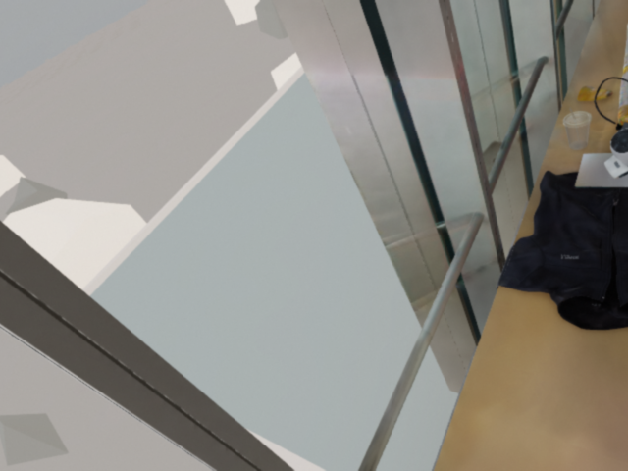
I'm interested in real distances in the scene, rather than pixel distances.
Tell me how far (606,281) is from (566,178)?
51.2 cm

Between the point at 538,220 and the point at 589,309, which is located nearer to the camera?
the point at 589,309

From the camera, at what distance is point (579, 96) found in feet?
6.020

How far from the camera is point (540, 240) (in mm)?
1374

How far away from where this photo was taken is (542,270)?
1.298 meters

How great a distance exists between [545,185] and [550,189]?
2.5 cm

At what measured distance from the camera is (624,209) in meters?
1.317

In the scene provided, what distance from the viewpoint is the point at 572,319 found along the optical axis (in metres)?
1.179

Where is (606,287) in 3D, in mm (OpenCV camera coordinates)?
(837, 143, 1162)

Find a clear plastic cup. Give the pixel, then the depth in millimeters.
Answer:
(579, 140), 1602 millimeters

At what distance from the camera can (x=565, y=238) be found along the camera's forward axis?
4.417ft

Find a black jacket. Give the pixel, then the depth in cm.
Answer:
[602,263], 121.2 cm

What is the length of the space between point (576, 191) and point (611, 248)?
0.958 ft

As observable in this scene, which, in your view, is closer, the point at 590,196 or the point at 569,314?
the point at 569,314

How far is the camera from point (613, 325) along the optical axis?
112.0 centimetres

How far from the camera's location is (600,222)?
1.321 meters

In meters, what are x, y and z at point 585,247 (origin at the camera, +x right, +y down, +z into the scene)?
(0.864, 0.038, 1.295)

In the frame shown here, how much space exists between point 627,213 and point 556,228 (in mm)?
201

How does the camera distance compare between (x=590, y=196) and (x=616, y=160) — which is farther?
(x=590, y=196)
